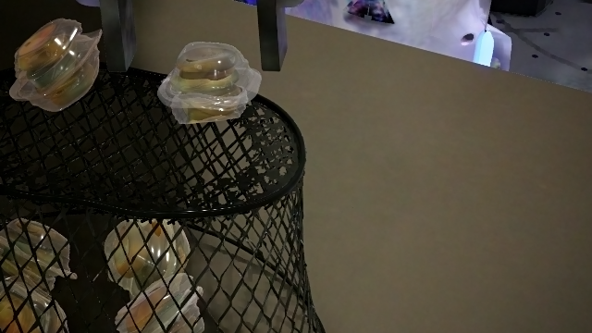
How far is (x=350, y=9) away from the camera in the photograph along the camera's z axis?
3.967 feet

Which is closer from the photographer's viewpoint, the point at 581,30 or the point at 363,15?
the point at 363,15

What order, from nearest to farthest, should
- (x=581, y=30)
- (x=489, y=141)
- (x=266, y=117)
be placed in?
(x=266, y=117), (x=489, y=141), (x=581, y=30)

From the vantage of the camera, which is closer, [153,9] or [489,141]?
[489,141]

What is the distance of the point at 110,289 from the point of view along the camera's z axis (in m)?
0.863

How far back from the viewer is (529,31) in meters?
1.473

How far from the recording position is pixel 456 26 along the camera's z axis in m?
1.223

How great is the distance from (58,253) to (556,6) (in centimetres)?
85.6

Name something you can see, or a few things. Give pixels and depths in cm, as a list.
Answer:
- black wire basket (272, 198): 74.8 cm
- packaged snack (210, 80): 76.2 cm

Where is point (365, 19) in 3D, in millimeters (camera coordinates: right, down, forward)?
(46, -97, 1207)

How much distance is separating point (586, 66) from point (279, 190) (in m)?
0.728

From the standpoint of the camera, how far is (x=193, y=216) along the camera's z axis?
0.733m

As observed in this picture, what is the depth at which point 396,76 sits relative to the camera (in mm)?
1054

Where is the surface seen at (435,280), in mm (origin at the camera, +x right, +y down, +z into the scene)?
(68, 56, 893)

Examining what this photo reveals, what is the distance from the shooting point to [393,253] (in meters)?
0.909

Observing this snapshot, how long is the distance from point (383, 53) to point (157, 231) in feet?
0.888

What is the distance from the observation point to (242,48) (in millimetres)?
1064

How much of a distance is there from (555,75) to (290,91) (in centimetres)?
44.1
